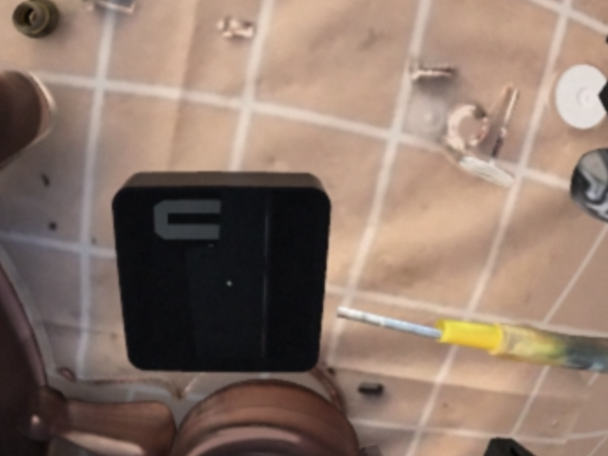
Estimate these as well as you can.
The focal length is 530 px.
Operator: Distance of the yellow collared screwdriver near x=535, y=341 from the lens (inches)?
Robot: 6.3 in.
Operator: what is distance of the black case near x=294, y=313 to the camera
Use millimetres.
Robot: 162 mm.
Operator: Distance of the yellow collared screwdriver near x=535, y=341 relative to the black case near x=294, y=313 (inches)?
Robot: 3.1 in.
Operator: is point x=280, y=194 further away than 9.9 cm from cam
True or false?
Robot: True.
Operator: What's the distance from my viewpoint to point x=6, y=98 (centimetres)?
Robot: 10.6 cm.
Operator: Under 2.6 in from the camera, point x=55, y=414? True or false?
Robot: False.
